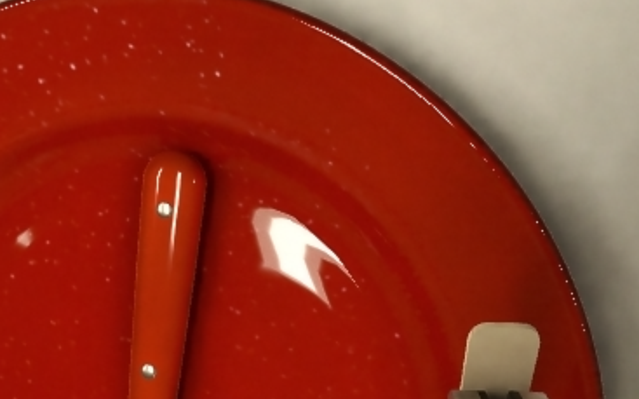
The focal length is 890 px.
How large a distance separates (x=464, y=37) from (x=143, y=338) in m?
0.126

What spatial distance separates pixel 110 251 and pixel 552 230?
13.1 cm

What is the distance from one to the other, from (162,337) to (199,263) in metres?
0.024

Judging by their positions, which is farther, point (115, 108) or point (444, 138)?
point (115, 108)

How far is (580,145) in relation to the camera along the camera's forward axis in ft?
0.798

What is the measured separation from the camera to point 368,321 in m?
0.262

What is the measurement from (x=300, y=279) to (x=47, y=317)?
0.276 ft

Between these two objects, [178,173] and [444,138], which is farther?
[178,173]

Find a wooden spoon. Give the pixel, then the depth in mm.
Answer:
(493, 358), 156 mm

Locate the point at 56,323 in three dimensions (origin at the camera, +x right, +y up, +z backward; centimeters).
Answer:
(-8.4, -3.9, -28.0)

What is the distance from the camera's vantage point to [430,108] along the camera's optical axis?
0.740 feet

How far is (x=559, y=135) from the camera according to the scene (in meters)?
0.244

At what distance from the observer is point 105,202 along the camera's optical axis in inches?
10.63

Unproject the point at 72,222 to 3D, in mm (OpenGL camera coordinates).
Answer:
(-76, -7, -273)

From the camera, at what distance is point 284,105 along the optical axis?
0.239 meters

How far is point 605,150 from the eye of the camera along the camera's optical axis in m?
0.242

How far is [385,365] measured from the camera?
263 mm
